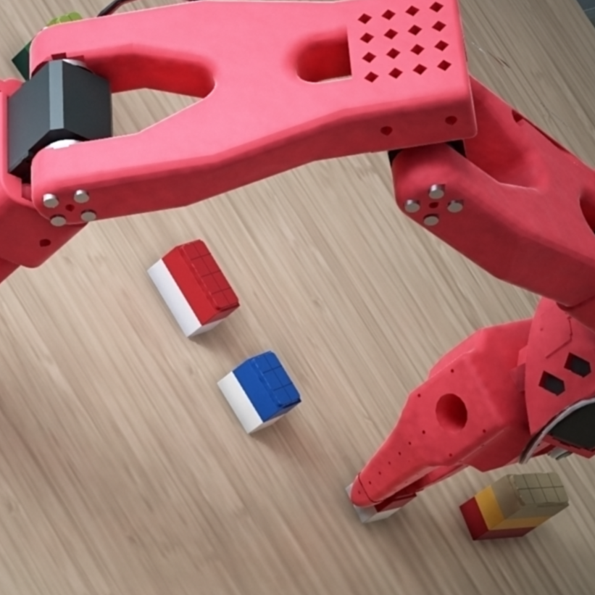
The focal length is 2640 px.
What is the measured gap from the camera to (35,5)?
3.554 feet

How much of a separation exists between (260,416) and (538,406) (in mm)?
121

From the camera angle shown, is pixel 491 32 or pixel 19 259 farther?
pixel 491 32

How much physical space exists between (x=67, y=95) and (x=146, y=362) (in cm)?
19.4

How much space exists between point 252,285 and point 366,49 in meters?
0.261

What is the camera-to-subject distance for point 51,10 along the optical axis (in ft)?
3.569

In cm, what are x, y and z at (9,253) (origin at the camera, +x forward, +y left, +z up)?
(86.3, 9.4, 1.4)

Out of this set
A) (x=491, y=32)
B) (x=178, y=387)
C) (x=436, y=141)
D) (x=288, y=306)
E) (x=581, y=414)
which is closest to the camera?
(x=436, y=141)

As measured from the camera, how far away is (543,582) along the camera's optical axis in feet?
3.618

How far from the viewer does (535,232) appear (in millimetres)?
867

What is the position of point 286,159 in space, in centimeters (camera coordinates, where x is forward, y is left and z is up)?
(83.1, 0.3, 4.3)

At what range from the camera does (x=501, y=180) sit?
90.0 cm

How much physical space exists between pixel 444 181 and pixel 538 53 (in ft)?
1.635

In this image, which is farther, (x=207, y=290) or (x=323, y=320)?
(x=323, y=320)

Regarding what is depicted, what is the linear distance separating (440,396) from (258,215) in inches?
6.42

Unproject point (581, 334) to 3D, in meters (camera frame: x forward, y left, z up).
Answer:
(0.953, -0.103, -0.013)

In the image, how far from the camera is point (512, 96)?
1.285 metres

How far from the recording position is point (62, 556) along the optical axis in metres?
0.932

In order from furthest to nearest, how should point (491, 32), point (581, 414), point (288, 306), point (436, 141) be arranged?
point (491, 32)
point (288, 306)
point (581, 414)
point (436, 141)

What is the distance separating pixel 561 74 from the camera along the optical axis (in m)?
1.326

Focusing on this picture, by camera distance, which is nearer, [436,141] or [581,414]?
[436,141]

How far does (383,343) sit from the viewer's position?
111.6 cm

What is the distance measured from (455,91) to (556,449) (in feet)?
0.744
